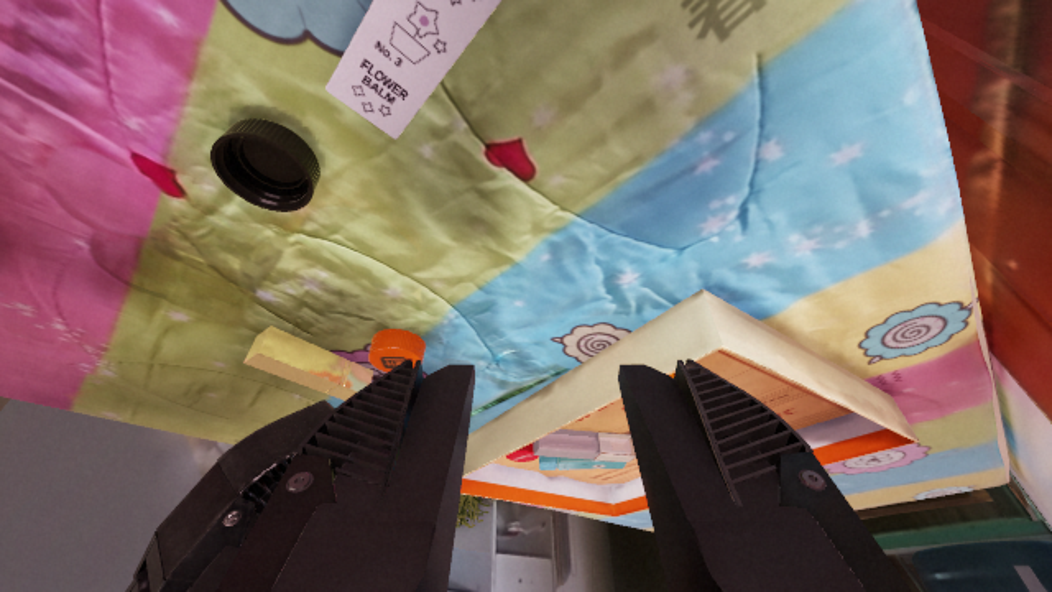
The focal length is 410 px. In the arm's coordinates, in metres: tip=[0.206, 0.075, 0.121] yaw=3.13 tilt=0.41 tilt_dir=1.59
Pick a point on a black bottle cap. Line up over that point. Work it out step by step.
Black bottle cap: pixel (268, 173)
Where the gripper would land: (541, 257)
Gap right in the image ≈ -0.102 m
Gap up in the image ≈ 0.046 m
Image right, in the arm's axes = (cos(yaw), sin(yaw)) = (cos(3.13), sin(3.13)) = (-1.000, 0.012)
Image up, in the arm's axes = (-sin(yaw), cos(yaw)) = (-0.012, -1.000)
Move = gap right × image right + gap up × image up = -0.102 × (-1.000, 0.012) + 0.046 × (-0.012, -1.000) = (0.101, -0.047) m
New position = tip + move = (0.206, 0.075) + (0.101, -0.047) = (0.307, 0.028) m
Distance to move = √(0.101² + (-0.047)²) = 0.111 m
Already lined up (within 0.02 m)? 0.111 ≥ 0.02, so no
